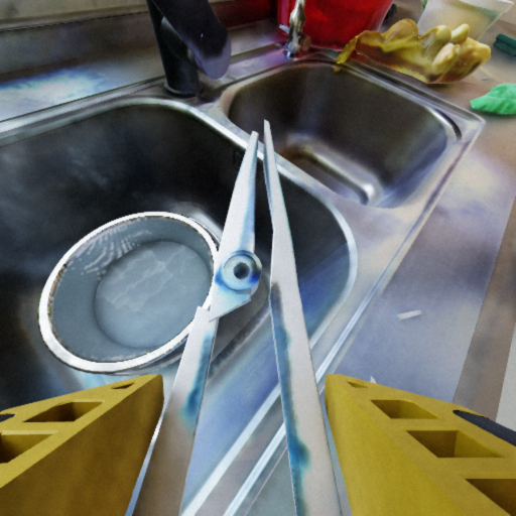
For a straight-on approach to the dark faucet lever near (196,33), shift the end effector 5.3 centimeters to the left and 24.2 centimeters up.
Projected onto the approach axis, the distance from the fingertips to the dark faucet lever near (196,33) comes to 13.7 centimeters.
Lining my fingers up with the silver metal bowl near (77,278) takes a sideways move of 22.1 centimeters to the left.
Ignoring sideways offset, the silver metal bowl near (77,278) is ahead of the fingertips along the approach axis by 16.4 centimeters.
